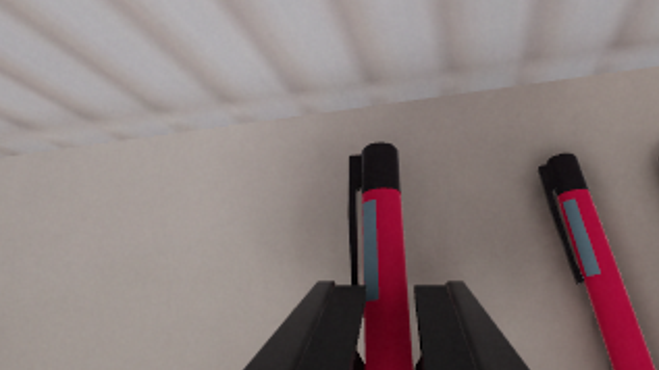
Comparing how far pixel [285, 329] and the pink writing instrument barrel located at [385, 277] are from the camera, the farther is the pink writing instrument barrel located at [385, 277].
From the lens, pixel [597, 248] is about 4.6 inches away.
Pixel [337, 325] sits 3.1 inches from the camera.
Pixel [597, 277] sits 4.5 inches from the camera.
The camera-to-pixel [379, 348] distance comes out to 3.7 inches.
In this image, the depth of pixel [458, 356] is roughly 2.5 inches.
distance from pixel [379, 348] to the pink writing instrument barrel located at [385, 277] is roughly 0.6 inches
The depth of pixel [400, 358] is 3.7 inches.
